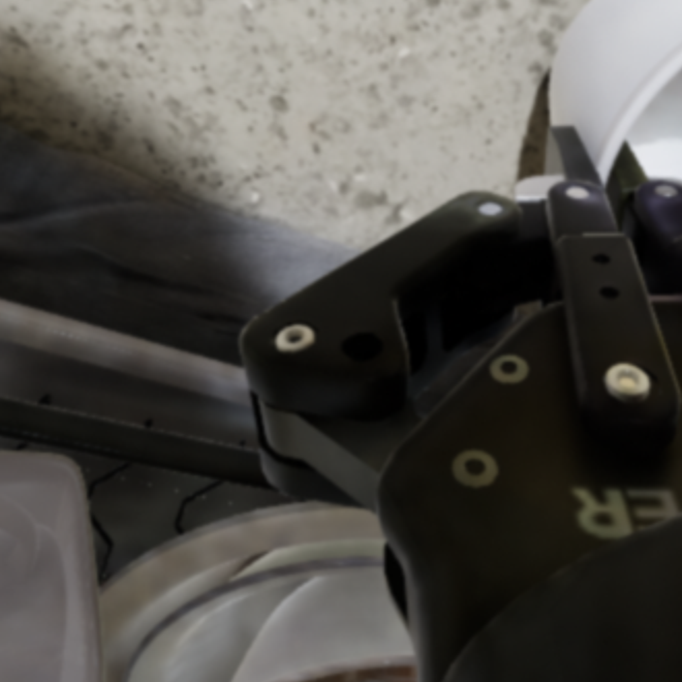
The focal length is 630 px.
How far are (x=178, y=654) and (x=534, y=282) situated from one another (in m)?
0.25

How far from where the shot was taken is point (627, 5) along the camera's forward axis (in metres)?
0.15

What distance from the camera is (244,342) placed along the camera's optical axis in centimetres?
9.3

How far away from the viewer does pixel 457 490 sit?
74 millimetres

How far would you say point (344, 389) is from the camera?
0.284 feet

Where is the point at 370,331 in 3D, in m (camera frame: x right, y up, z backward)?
(0.005, 0.002, -0.091)

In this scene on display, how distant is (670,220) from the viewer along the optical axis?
0.10m

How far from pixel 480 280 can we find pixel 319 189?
0.17m

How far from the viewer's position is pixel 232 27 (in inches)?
9.30

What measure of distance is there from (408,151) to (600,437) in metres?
0.21

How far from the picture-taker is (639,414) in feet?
0.22

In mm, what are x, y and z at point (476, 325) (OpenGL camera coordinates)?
(28, 4, -124)

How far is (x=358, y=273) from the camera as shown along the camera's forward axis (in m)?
0.10

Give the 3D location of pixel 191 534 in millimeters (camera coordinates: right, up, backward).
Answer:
(-47, -61, -255)

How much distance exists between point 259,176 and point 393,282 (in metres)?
0.19

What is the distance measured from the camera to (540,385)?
0.273 feet
